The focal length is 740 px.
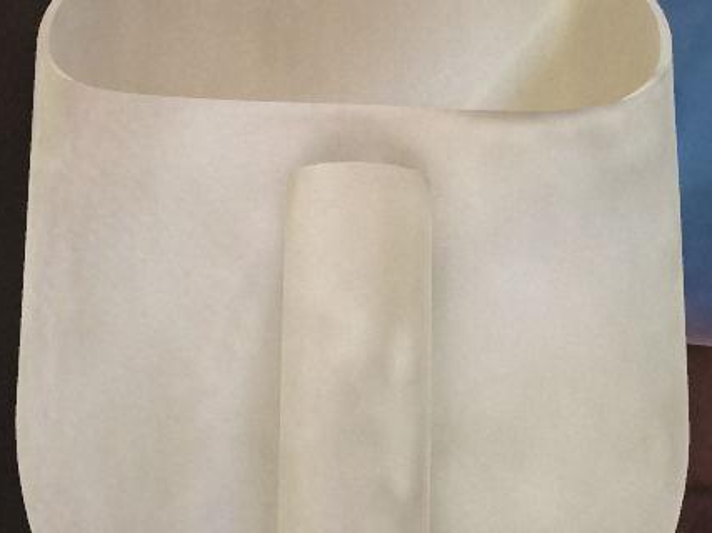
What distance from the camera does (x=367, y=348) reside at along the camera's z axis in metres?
0.103

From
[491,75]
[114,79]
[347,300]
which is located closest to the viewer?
[347,300]

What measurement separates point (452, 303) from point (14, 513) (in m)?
0.166

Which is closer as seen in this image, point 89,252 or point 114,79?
point 89,252

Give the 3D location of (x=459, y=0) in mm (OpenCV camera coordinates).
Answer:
(35, -90, 253)

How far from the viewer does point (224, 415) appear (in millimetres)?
133

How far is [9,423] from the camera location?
0.224m

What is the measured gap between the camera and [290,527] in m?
0.105

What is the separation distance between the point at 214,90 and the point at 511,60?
95mm

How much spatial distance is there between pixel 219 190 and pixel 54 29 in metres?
0.079

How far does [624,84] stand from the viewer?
0.191 metres

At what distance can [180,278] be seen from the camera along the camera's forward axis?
0.411ft

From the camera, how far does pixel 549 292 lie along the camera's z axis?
0.410 feet

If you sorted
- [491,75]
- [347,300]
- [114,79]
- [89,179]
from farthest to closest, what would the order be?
[491,75]
[114,79]
[89,179]
[347,300]

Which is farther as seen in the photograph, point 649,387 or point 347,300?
point 649,387

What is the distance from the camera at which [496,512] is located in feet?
0.434

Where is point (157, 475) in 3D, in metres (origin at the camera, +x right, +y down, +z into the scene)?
(-0.035, 0.037, 0.131)

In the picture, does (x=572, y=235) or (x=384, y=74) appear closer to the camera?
(x=572, y=235)

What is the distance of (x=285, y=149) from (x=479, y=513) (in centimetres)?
7.3

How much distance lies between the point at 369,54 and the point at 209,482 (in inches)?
6.74

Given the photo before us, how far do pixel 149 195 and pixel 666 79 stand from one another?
9.6cm

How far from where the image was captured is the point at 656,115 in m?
0.131

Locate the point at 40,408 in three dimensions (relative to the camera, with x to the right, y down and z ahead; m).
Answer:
(-0.057, 0.026, 0.134)
